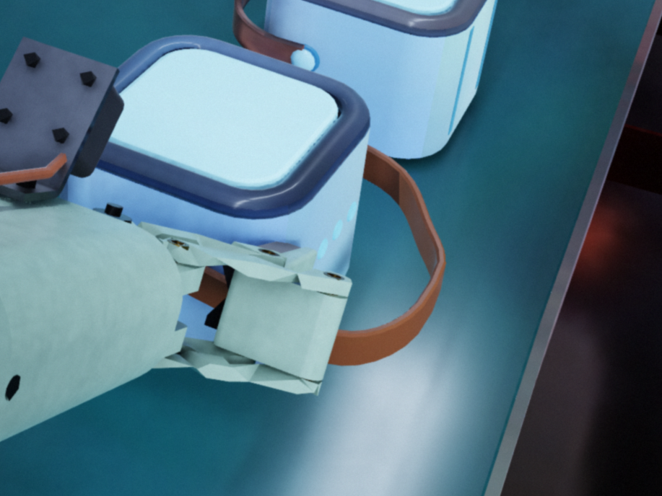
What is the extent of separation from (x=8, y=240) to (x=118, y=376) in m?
0.051

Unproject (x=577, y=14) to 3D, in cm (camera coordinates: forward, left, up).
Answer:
(75.1, -12.3, 11.6)

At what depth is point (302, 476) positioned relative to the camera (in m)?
0.507

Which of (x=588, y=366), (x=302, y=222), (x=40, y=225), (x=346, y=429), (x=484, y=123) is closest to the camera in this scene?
(x=40, y=225)

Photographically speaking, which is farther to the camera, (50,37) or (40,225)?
(50,37)

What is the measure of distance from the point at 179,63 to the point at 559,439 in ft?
3.660

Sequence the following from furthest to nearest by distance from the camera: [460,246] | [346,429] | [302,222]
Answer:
[460,246] > [346,429] > [302,222]

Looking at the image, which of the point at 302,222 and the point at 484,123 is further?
the point at 484,123

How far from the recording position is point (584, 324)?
1.698m

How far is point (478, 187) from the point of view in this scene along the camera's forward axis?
0.636m

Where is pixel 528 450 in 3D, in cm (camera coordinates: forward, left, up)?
(154.5, -20.1, -20.5)

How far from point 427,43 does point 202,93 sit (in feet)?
0.426

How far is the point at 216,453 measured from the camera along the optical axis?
51.0 centimetres

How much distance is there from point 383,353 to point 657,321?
4.210 feet

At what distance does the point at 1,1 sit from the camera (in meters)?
0.696

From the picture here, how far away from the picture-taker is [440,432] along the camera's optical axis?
529 mm

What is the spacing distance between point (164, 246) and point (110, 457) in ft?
0.491

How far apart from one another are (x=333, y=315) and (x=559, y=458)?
1.174 metres

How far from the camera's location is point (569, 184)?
645mm

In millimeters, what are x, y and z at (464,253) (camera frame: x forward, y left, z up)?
(603, -53, -2)

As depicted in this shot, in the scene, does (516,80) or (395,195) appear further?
(516,80)

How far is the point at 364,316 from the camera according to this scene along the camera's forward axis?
569mm

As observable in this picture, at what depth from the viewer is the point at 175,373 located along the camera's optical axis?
53.5cm
